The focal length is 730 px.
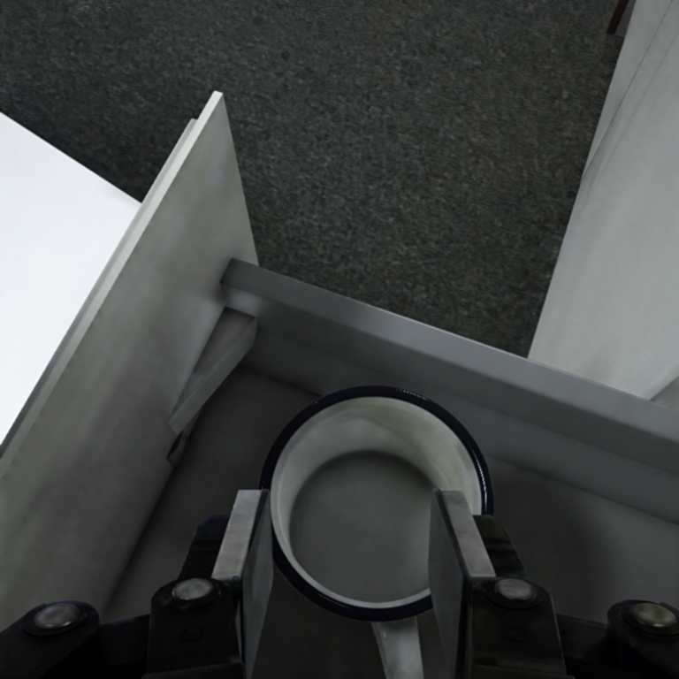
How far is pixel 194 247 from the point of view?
11.94 inches

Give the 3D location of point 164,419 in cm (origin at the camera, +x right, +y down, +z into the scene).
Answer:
(-8.1, 3.7, 33.9)

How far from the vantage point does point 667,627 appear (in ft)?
0.331

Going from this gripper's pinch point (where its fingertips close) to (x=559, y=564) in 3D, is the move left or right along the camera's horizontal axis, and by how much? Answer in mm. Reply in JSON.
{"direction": "right", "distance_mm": 105}

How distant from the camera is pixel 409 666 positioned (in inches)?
10.81

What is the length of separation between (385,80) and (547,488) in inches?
45.60

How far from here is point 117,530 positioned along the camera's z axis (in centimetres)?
32.9

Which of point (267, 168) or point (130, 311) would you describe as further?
point (267, 168)

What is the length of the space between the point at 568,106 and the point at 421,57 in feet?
0.965

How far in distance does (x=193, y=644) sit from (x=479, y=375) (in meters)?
0.249

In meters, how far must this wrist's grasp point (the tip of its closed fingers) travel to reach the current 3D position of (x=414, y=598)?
0.135

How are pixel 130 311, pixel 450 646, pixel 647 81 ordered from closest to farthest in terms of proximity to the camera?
pixel 450 646 < pixel 130 311 < pixel 647 81

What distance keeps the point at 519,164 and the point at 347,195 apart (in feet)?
1.026

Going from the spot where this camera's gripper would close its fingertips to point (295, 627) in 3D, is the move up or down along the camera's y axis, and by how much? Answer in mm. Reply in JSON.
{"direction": "down", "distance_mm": 95}

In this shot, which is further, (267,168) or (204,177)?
(267,168)

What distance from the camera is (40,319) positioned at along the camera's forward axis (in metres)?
0.365

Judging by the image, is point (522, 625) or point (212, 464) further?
point (212, 464)

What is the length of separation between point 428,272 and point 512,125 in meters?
0.348

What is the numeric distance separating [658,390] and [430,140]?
40.84 inches

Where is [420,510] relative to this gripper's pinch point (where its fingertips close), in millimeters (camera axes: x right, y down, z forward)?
(38, 44, 208)

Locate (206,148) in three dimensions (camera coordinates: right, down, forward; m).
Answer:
(-0.051, -0.073, 0.282)

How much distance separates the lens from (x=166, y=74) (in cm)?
139.1

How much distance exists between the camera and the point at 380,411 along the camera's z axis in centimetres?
31.5

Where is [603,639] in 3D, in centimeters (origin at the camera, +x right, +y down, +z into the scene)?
(3.9, 4.4, 10.8)

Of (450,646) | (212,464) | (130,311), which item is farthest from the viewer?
(212,464)

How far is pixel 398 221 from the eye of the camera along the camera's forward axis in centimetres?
125.8

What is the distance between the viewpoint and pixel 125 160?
1.311 meters
